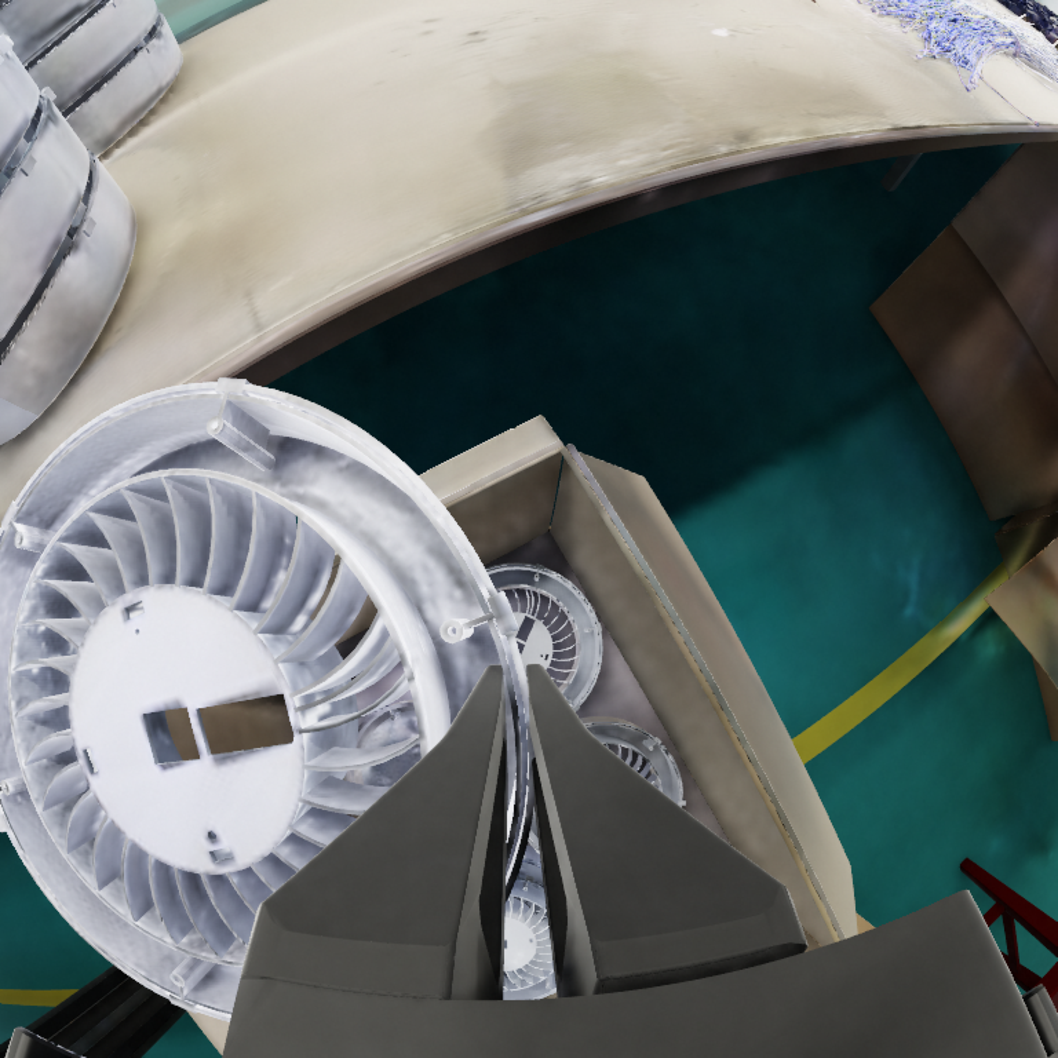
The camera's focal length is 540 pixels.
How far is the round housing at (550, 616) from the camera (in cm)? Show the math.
Real span: about 13.9 cm
Edge pixels: (530, 563), (583, 702)
Apparent span = sqrt((583 - 530)^2 + (702 - 563)^2) = 149 px
Distance from the camera = focal length * real span / apparent span = 540 * 13.9 / 149 = 50.4 cm
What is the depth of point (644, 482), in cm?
43.3
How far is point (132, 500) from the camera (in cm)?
10.4
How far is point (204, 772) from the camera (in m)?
0.10
